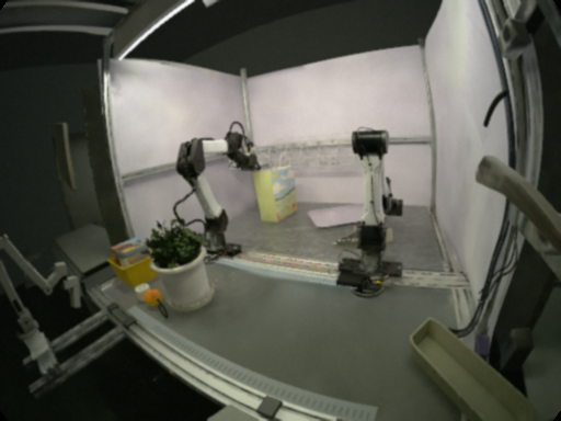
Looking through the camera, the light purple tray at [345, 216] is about 120 cm away.
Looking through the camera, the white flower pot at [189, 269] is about 58 cm away.
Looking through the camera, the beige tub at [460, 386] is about 25 cm away.
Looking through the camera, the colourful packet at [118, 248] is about 73 cm away.
